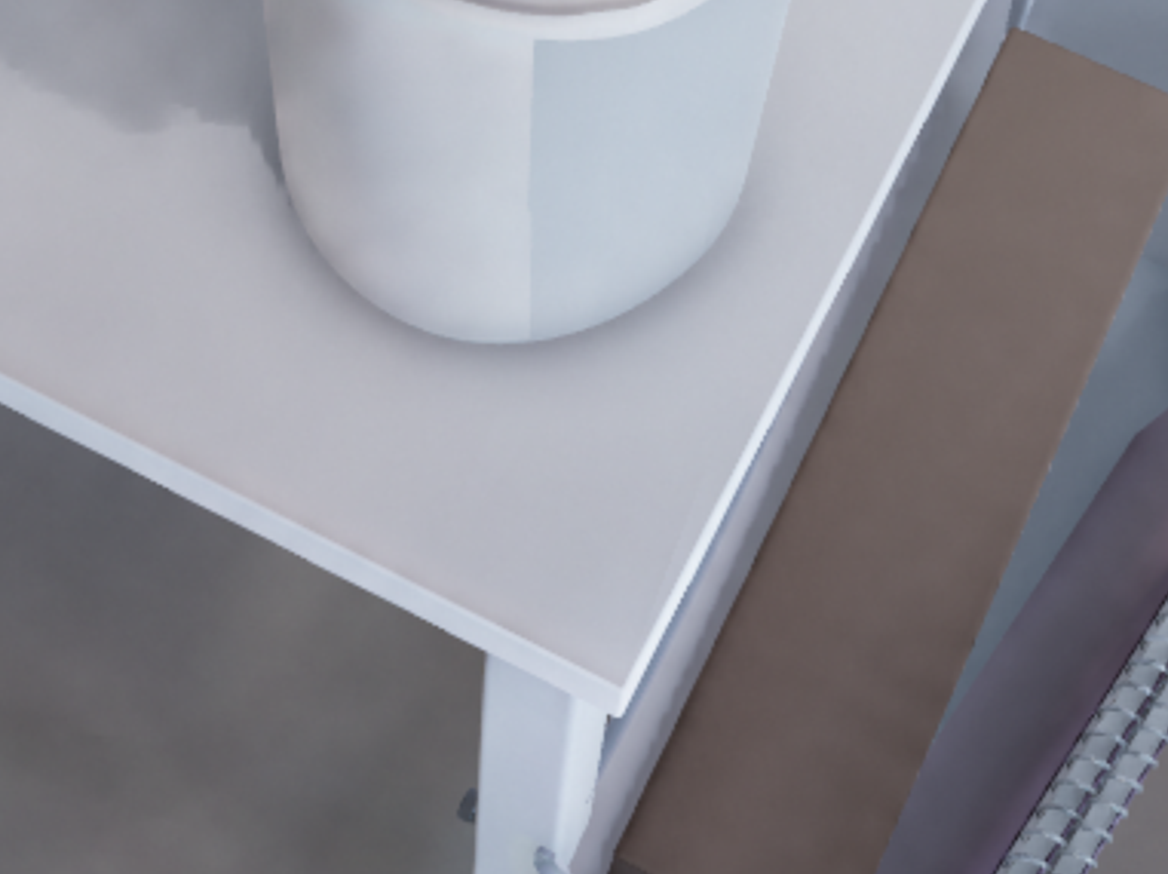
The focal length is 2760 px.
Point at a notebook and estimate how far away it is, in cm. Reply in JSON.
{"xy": [1019, 759], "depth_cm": 74.5}
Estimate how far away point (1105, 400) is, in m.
0.965
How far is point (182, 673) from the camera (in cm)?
126.9
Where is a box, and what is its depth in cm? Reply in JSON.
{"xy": [912, 575], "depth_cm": 72.2}
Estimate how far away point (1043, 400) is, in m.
0.748
